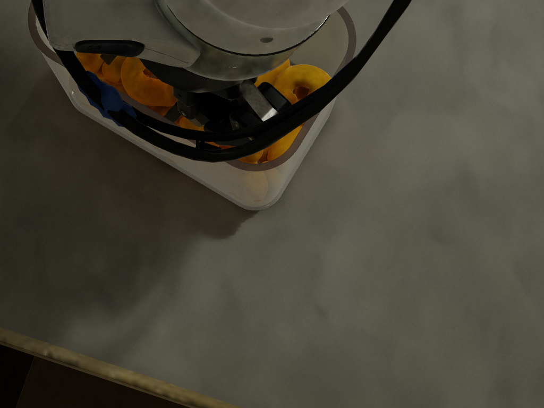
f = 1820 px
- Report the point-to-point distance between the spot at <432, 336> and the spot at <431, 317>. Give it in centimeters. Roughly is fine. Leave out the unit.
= 1
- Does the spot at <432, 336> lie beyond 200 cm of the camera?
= no
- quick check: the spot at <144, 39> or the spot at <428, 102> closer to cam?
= spot at <144, 39>
